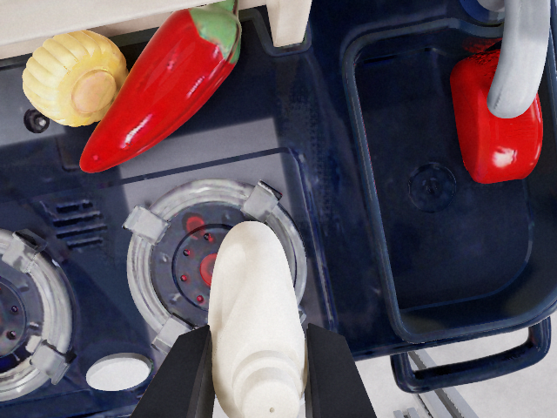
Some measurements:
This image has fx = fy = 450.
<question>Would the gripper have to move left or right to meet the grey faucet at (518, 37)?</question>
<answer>right</answer>
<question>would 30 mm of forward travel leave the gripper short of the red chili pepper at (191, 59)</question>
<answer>yes</answer>
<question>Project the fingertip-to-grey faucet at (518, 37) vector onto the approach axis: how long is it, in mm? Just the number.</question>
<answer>73</answer>
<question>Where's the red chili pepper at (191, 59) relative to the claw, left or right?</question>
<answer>left</answer>
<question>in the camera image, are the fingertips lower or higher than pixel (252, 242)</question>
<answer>lower</answer>
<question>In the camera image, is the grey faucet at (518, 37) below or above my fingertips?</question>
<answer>above</answer>
